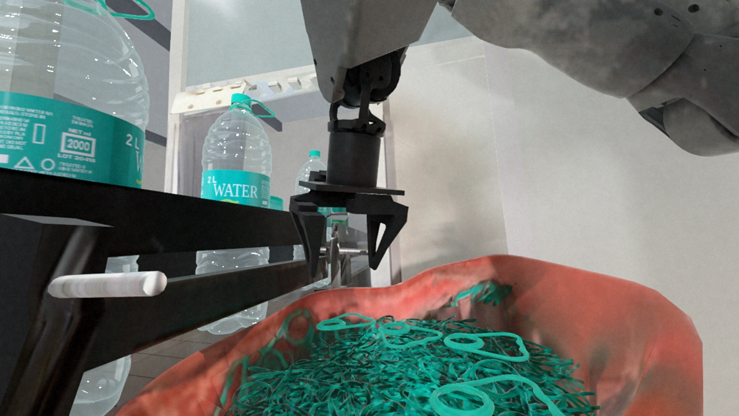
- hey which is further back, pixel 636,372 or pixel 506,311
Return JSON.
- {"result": "pixel 506,311"}
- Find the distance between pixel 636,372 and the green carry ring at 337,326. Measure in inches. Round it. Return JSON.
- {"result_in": 9}
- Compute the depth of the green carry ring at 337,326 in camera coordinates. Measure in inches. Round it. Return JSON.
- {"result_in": 11}
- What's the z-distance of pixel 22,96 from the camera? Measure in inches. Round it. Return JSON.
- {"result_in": 6}
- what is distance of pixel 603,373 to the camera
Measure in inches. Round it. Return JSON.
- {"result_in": 6}
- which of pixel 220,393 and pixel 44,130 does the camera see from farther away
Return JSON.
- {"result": "pixel 220,393"}
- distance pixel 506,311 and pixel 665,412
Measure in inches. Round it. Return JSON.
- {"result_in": 8}
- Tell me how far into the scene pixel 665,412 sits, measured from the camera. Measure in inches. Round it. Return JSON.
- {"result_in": 3}
